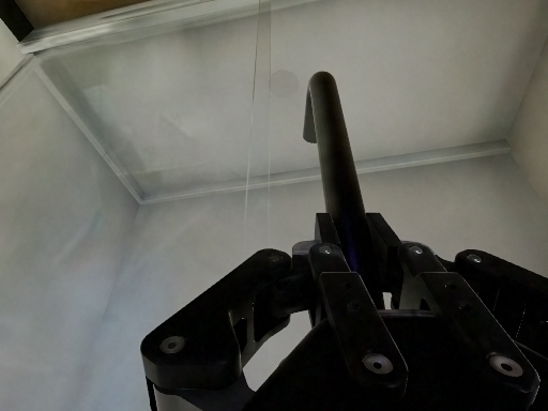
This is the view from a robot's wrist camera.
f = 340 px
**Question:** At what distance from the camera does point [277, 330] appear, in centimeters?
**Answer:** 12.0

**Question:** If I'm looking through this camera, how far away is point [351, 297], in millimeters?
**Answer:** 90

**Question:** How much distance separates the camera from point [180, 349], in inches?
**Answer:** 3.1

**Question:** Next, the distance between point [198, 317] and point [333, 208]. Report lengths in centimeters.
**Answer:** 9.2

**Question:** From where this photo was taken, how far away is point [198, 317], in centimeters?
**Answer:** 8.9

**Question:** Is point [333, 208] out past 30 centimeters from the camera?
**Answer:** No

